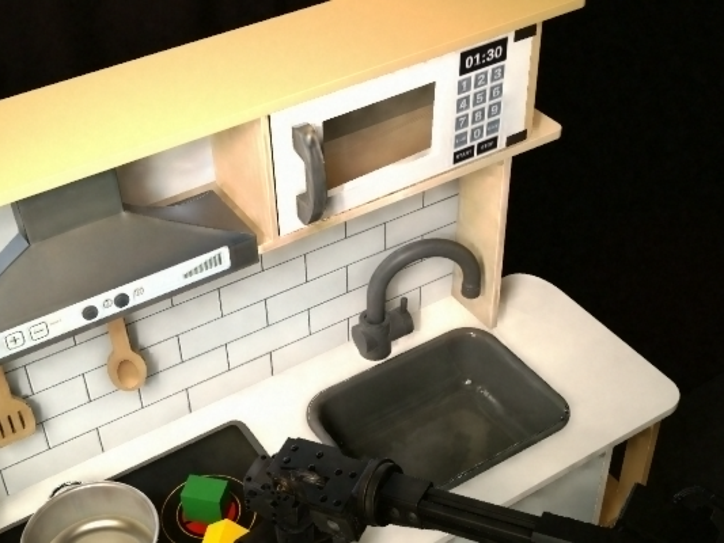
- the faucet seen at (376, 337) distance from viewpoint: 113.5 cm
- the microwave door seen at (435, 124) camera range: 93.3 cm
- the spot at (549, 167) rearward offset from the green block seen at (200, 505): 140.2 cm
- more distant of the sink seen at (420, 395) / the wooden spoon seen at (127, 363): the sink
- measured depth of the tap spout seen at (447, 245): 109.3 cm
